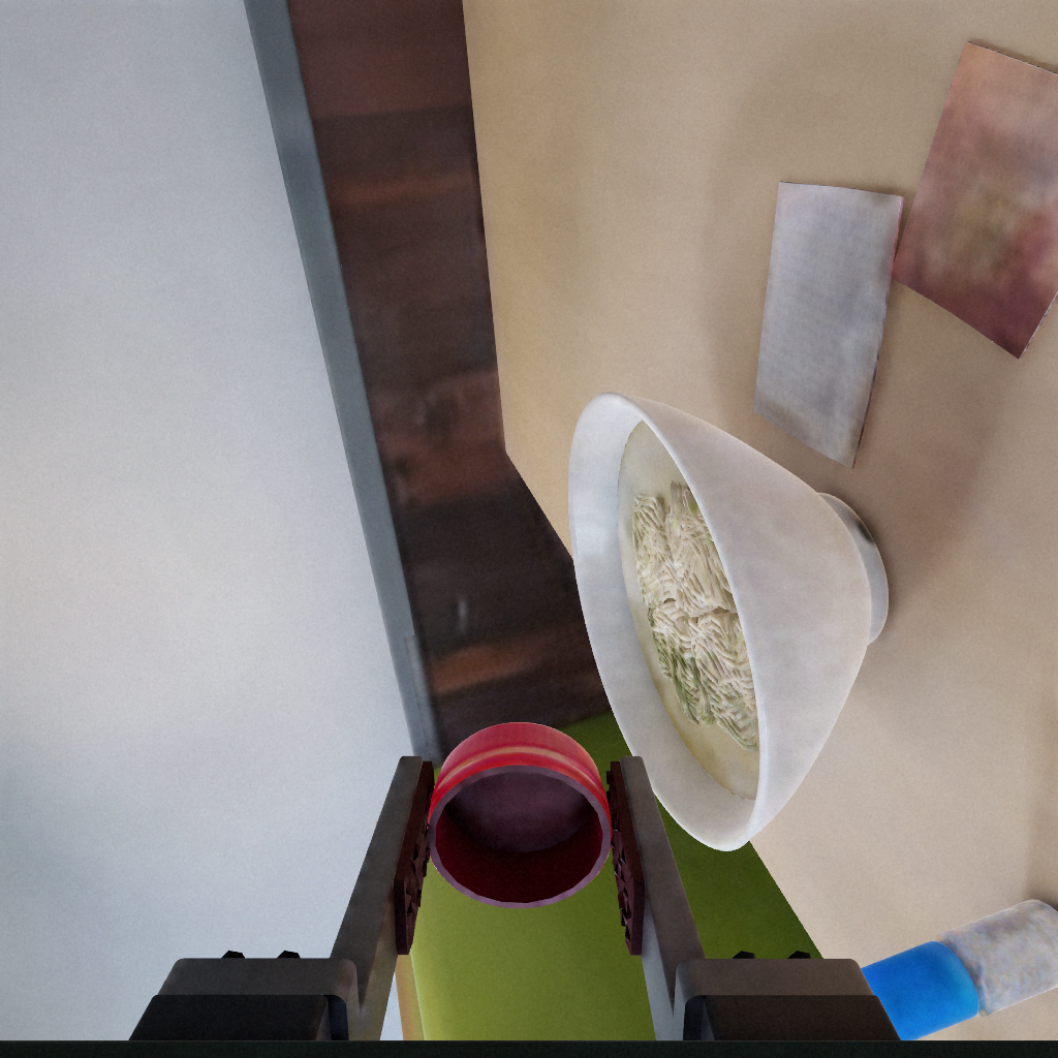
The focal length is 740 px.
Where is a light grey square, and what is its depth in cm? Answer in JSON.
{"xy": [820, 277], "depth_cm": 32.5}
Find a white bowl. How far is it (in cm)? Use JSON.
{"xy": [805, 646], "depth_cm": 25.6}
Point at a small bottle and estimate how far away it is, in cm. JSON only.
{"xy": [1018, 952], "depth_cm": 26.2}
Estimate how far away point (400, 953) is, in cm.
13.8
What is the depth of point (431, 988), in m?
1.005
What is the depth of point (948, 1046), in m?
0.089
